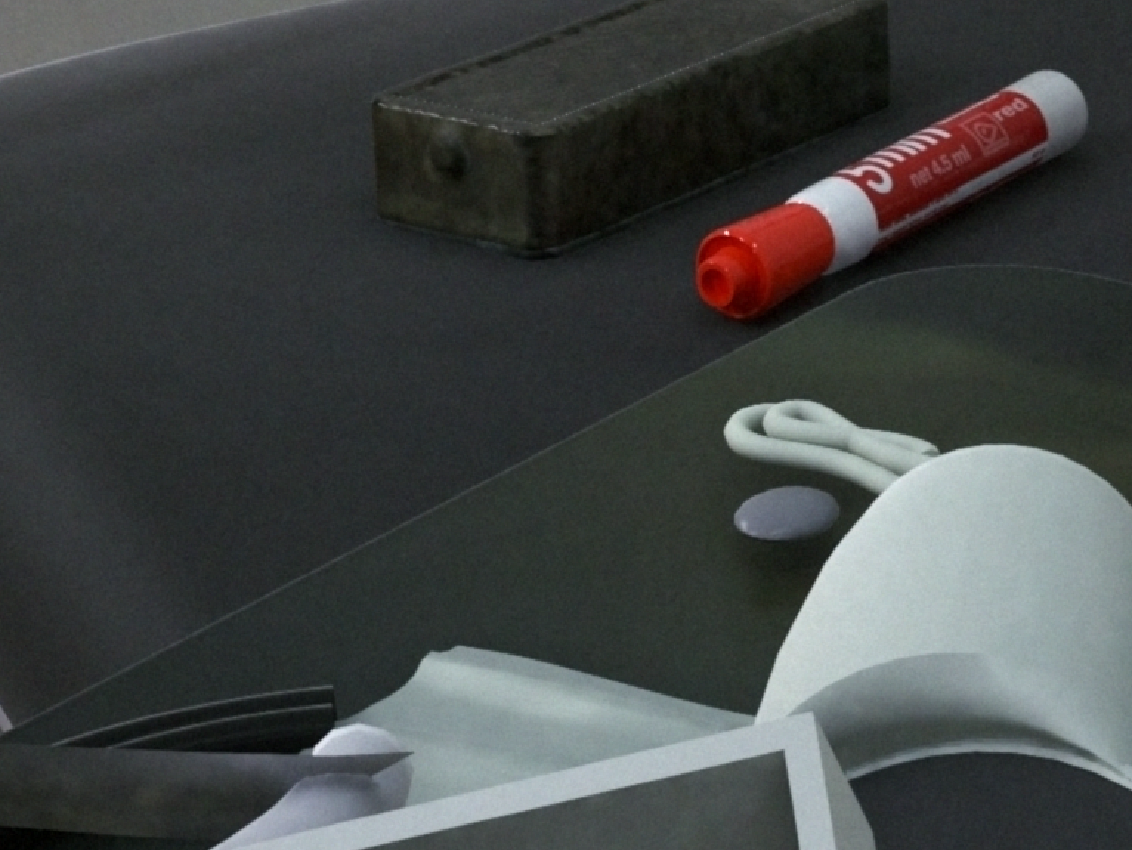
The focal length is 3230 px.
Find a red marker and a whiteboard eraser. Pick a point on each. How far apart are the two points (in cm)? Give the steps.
Red marker: pixel (1044, 110), depth ≈ 68.4 cm
Whiteboard eraser: pixel (655, 102), depth ≈ 66.9 cm
Gap in the image plane ≈ 8.2 cm
Depth gap = 68.4 - 66.9 = 1.5 cm
Distance = √(gap in the image plane² + depth gap²) = √(8.2² + 1.5²) = 8.3 cm
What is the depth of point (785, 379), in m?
0.40
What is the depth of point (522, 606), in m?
0.35
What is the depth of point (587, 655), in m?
0.34
